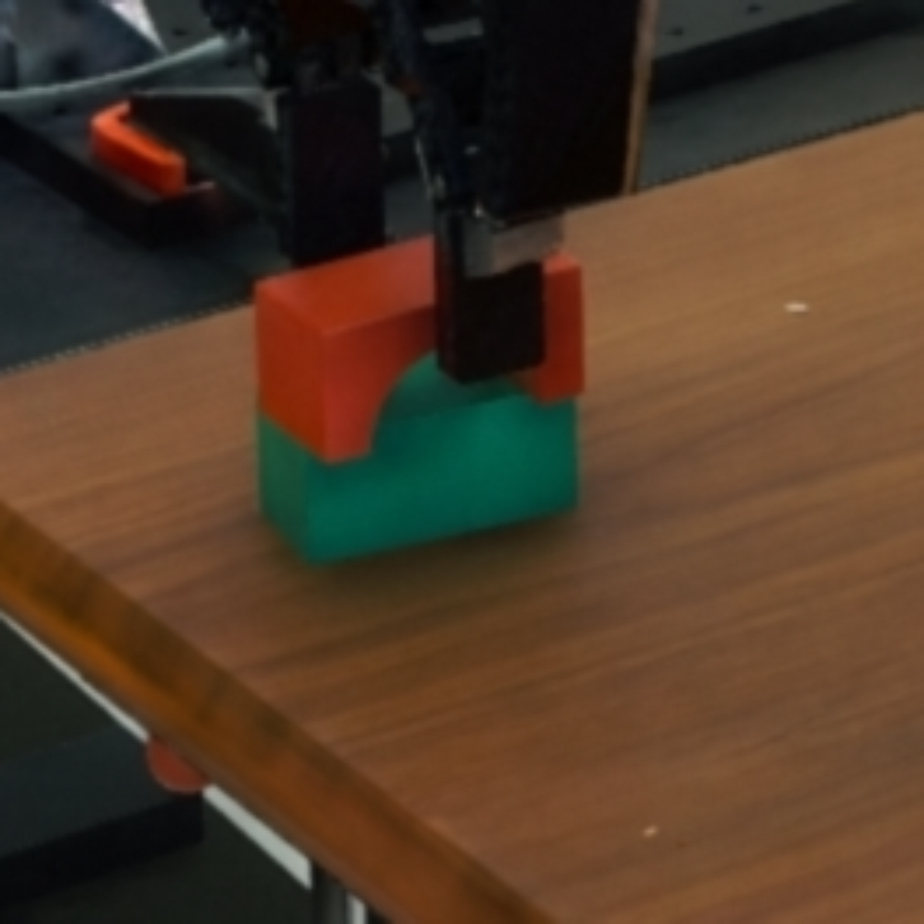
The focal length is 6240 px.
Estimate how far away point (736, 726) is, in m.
1.191
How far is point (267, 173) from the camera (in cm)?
147.3
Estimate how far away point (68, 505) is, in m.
1.285
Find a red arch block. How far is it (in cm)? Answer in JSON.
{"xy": [330, 386], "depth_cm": 122.7}
